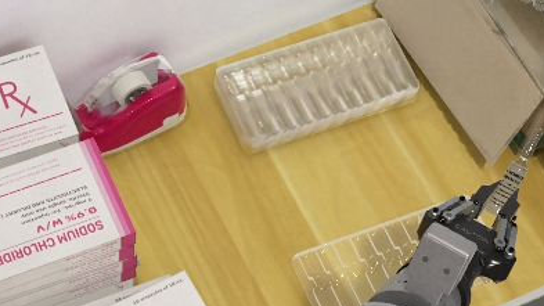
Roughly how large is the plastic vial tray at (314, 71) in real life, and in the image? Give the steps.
Real size ≈ 21.3 cm
Opposite edges: (225, 113), (405, 56)
Apparent size = √((405 − 225)² + (113 − 56)²) = 189 px
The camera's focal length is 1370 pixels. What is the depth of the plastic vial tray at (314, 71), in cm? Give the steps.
Distance from the camera = focal length × real size / apparent size = 1370 × 21.3 / 189 = 154.4 cm
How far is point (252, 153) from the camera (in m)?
1.495
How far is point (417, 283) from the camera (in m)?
1.146
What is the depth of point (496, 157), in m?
1.451
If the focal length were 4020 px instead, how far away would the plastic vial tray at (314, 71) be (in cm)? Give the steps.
Distance from the camera = focal length × real size / apparent size = 4020 × 21.3 / 189 = 453.0 cm
